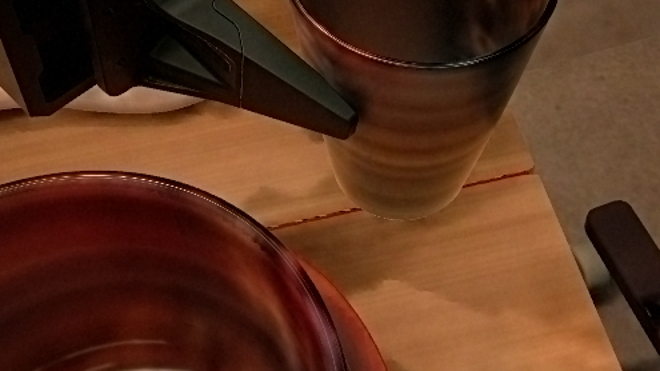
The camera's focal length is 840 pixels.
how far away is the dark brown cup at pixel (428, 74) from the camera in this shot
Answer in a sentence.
The camera is 20 centimetres from the dark brown cup at pixel (428, 74).

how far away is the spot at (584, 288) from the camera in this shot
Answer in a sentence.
The camera is 30 centimetres from the spot at (584, 288).

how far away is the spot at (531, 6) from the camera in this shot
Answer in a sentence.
The camera is 24 centimetres from the spot at (531, 6).

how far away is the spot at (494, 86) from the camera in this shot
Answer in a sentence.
The camera is 22 centimetres from the spot at (494, 86).

